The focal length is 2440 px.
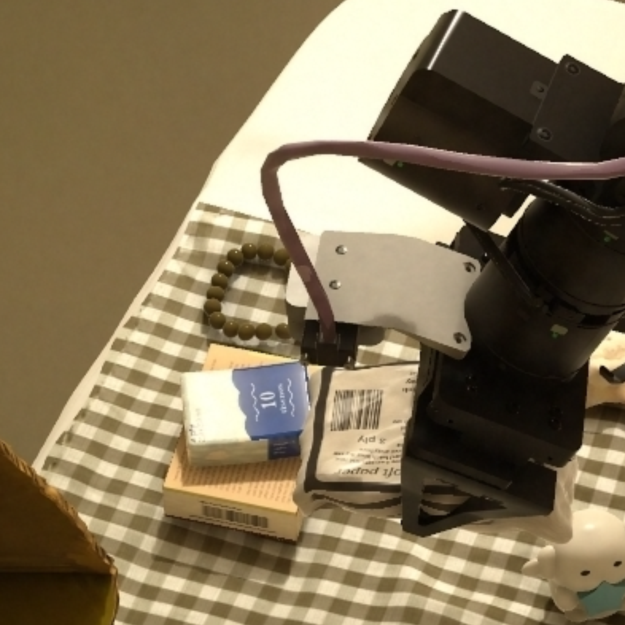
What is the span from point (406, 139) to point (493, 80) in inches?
1.61

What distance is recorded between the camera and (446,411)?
98.8 centimetres

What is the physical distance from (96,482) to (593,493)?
279 millimetres

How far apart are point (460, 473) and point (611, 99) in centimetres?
17.0

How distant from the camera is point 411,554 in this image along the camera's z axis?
1.339 m

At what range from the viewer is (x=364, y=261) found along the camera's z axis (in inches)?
40.29

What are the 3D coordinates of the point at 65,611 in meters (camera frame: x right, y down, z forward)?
(-0.107, 0.130, 1.059)

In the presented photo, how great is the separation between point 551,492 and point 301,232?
497 millimetres

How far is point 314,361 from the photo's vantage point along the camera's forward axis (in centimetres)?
101.0

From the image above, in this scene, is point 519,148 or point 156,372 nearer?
point 519,148

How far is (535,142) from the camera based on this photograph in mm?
914

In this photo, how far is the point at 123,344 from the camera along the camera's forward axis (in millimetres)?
1439

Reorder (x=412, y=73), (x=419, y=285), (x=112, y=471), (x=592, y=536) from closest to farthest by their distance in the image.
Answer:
(x=412, y=73) → (x=419, y=285) → (x=592, y=536) → (x=112, y=471)

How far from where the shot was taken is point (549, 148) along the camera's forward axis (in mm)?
914

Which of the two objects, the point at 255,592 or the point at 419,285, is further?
the point at 255,592

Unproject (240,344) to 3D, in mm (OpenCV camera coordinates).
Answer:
(-42, 19, 1443)

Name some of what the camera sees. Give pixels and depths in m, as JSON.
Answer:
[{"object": "white toy", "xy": [590, 557], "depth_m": 1.273}, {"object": "tan medicine carton", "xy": [247, 511], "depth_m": 1.337}, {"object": "brown bead bracelet", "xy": [218, 288], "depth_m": 1.452}]

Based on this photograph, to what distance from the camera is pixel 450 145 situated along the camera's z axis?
0.934m
